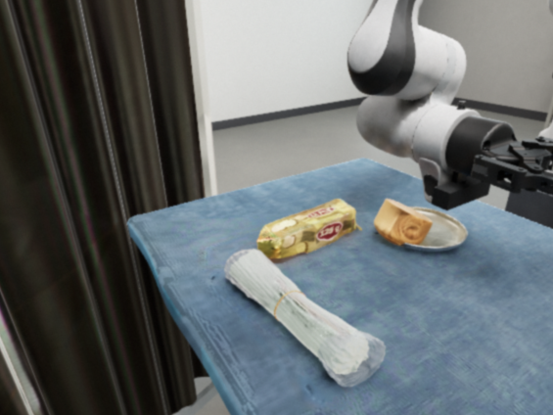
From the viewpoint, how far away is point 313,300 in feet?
1.665

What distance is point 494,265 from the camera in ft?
1.875

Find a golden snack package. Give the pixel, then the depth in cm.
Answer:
(310,237), 59.9 cm

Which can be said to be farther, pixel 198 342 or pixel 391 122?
pixel 391 122

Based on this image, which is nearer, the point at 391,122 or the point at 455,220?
the point at 391,122

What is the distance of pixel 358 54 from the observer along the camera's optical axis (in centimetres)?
52.0

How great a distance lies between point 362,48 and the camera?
0.515 meters

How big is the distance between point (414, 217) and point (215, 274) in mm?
300

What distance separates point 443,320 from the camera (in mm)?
473

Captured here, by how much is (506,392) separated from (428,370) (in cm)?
7.0

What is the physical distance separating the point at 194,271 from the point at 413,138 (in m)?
0.359

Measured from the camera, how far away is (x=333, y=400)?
0.376 meters

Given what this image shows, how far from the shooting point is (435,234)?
0.651m

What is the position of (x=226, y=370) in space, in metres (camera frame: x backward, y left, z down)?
(-0.410, 0.052, 0.168)

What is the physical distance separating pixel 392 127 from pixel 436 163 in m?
0.085

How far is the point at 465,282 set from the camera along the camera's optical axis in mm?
538

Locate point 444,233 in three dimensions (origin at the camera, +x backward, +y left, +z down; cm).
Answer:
(-65.2, -27.2, 4.2)

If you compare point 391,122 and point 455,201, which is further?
point 391,122
